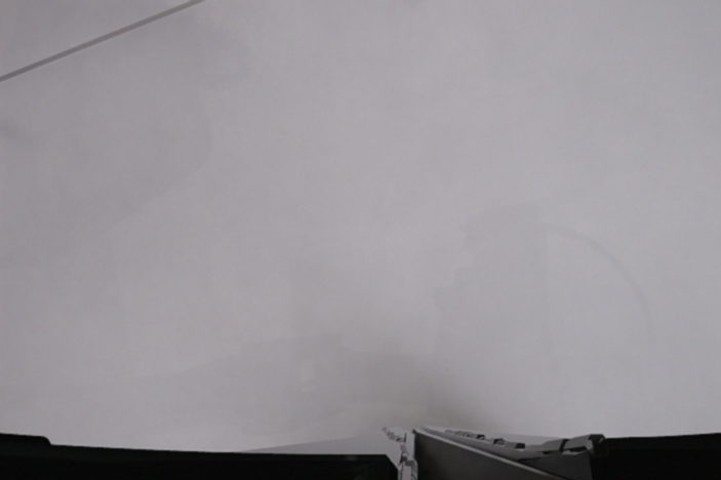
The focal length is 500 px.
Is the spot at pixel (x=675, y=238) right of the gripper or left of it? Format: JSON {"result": "right"}
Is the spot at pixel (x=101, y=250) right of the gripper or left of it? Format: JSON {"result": "left"}
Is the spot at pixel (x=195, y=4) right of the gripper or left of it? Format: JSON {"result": "left"}
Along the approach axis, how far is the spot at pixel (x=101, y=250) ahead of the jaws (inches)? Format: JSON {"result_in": 4.2}
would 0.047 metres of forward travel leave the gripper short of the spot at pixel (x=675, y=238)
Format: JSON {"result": true}
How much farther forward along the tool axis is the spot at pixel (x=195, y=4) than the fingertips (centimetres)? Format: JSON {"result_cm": 14.8}
